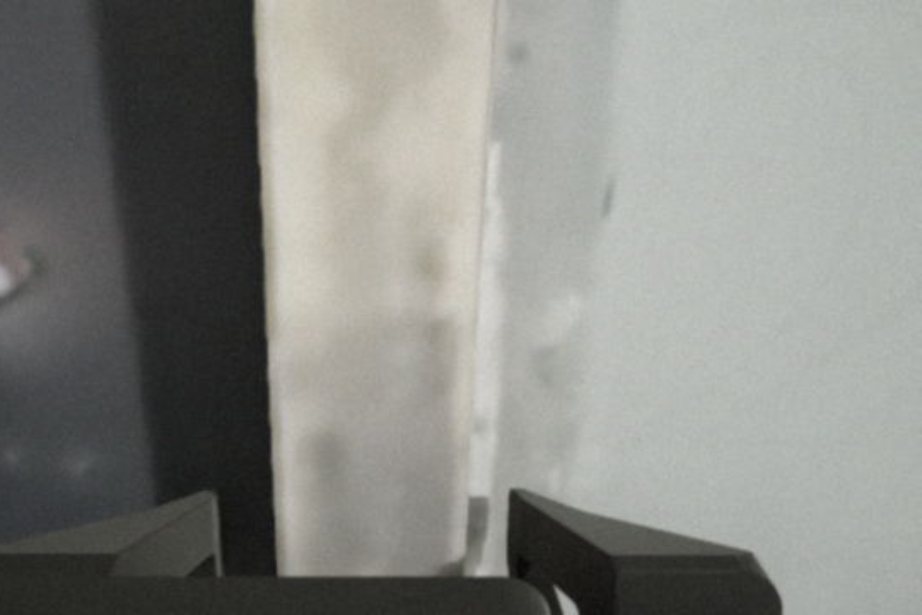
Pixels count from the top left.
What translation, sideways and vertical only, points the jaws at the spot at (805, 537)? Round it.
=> 9 cm right and 1 cm down
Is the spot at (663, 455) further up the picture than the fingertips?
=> yep
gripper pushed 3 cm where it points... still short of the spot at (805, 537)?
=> nope
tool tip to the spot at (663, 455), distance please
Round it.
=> 6 cm
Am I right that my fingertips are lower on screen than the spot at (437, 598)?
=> nope
